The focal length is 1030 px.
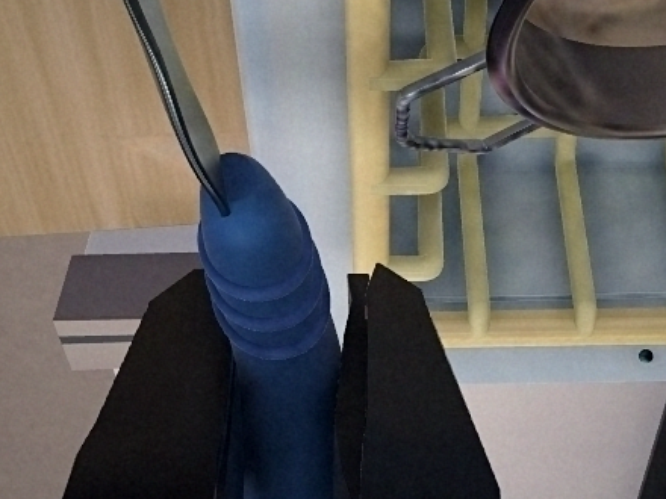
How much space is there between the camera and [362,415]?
11.4 cm

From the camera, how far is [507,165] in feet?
0.92

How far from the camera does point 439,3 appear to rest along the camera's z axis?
0.21 m

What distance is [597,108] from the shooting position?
0.705ft

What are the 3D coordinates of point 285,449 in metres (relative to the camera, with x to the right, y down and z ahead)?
(-0.006, 0.024, 0.124)

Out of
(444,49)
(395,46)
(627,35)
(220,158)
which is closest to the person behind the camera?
(220,158)

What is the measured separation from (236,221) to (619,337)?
0.538ft

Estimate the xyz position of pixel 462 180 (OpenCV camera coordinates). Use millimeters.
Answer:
(34, -18, 270)

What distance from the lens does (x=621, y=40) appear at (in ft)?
0.74

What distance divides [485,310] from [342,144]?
0.188 ft

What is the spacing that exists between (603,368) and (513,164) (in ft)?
0.20

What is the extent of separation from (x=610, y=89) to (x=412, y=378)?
0.12 m

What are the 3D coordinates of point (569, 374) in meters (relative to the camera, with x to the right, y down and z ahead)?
(0.061, 0.032, 0.265)

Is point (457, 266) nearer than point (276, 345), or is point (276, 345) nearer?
point (276, 345)

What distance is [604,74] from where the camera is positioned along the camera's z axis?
220mm

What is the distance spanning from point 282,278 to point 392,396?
1.9 cm

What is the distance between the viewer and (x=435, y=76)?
19.3 centimetres

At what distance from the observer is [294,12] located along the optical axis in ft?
0.63

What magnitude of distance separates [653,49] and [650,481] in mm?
219

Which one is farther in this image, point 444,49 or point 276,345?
point 444,49

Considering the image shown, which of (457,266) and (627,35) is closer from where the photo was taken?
(627,35)

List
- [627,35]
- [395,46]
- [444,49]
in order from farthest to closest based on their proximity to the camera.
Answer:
[395,46]
[627,35]
[444,49]

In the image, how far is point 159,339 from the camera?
0.12m
